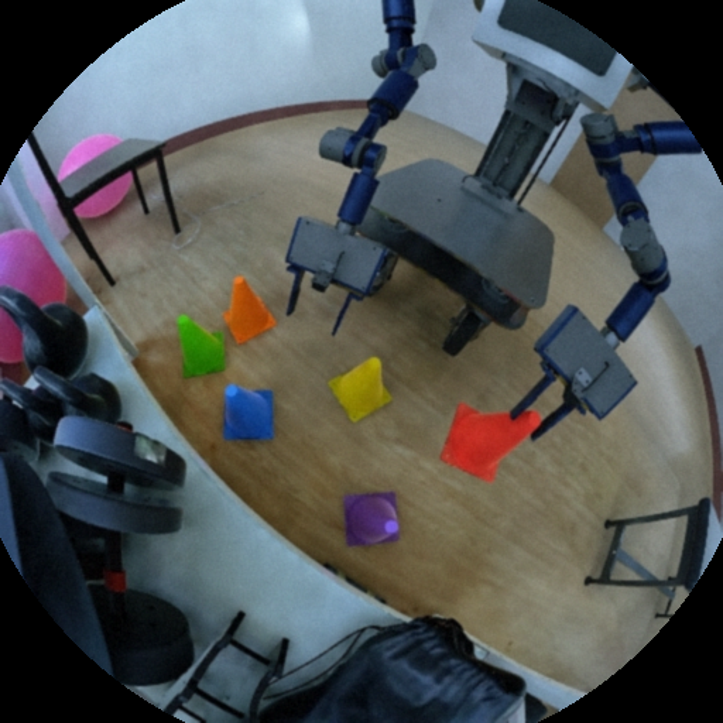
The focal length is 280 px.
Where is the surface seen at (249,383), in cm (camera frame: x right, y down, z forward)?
(-29.6, 5.8, 69.0)

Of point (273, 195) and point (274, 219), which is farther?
point (273, 195)

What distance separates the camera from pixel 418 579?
530 mm

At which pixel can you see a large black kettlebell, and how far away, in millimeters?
[60,352], 281 millimeters

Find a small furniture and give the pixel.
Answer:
(119, 164)

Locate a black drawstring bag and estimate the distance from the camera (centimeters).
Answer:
(391, 664), 18.8 centimeters

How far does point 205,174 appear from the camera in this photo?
114.5 centimetres

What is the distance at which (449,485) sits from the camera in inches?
25.97

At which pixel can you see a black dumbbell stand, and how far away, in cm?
(280, 661), 19.3 cm

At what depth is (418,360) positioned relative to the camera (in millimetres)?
817

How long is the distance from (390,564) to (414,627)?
13.83 inches

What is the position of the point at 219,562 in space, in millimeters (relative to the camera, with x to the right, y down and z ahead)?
(-209, 296, 294)

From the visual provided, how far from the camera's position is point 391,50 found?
0.29m

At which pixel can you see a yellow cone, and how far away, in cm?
(360, 390), 64.1 cm

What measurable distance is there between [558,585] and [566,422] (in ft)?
1.96

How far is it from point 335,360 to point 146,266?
0.84 meters

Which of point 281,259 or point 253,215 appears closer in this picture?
point 281,259

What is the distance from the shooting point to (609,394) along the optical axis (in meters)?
0.28

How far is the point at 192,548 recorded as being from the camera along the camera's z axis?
11.55 inches

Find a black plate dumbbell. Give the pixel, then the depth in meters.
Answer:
(117, 449), 0.191 meters

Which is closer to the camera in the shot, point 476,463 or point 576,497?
point 476,463

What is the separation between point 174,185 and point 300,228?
1.38 meters

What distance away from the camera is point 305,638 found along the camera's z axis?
0.26 m
